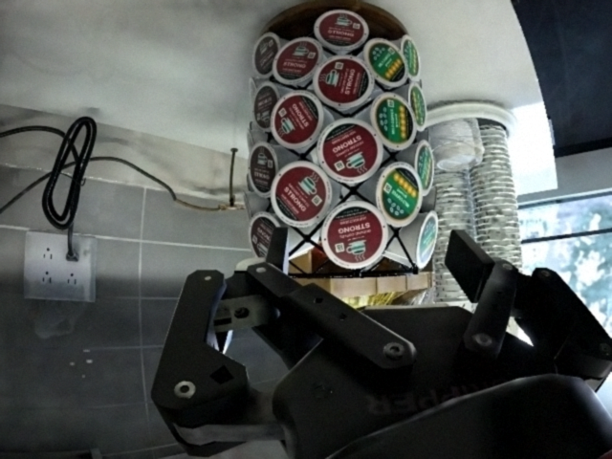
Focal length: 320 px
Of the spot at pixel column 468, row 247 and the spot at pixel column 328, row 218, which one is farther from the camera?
the spot at pixel column 328, row 218
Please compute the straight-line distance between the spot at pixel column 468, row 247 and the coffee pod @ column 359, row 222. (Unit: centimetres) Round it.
10 cm
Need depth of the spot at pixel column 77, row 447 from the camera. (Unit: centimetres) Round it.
37 cm
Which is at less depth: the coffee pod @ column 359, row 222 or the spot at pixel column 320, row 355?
the spot at pixel column 320, row 355
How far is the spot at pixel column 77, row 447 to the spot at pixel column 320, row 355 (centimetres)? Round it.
62 cm
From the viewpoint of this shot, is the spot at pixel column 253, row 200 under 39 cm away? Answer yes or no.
yes
